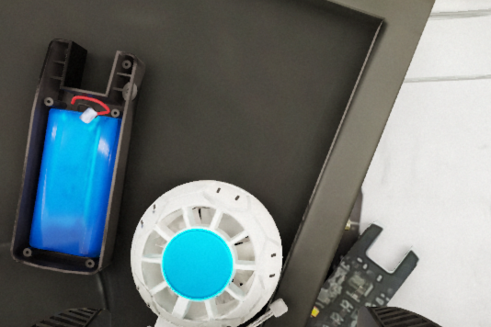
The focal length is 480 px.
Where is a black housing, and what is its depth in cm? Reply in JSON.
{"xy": [68, 237], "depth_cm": 23.0}
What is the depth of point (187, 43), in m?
0.249
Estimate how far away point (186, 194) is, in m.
0.198
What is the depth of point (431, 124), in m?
0.313
